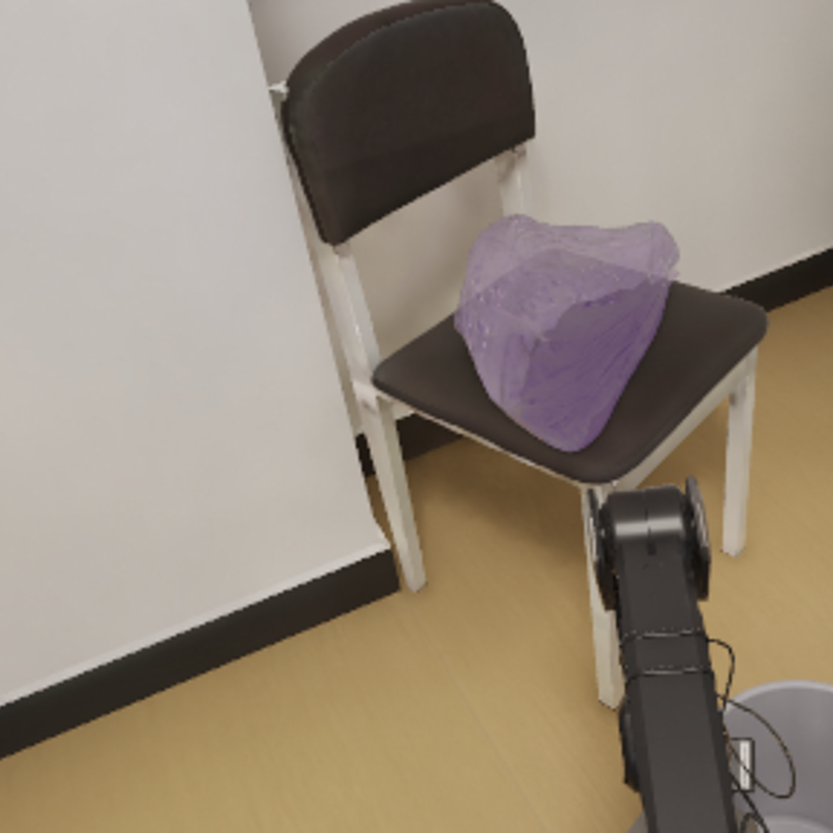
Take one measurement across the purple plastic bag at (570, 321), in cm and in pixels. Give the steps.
True size ≈ 23.4 cm
Opposite edges: (462, 281), (645, 349)
Size in the image = √((645 - 462)² + (349 - 281)²) = 195 px
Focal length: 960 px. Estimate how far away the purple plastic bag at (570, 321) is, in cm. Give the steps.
Distance = focal length · true size / size in the image = 960 · 23.4 / 195 = 115.2 cm
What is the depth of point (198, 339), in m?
1.134
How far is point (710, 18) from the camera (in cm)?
158.2
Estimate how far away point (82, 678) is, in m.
1.302
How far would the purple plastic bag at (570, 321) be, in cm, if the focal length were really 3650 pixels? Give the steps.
Distance = focal length · true size / size in the image = 3650 · 23.4 / 195 = 438.0 cm
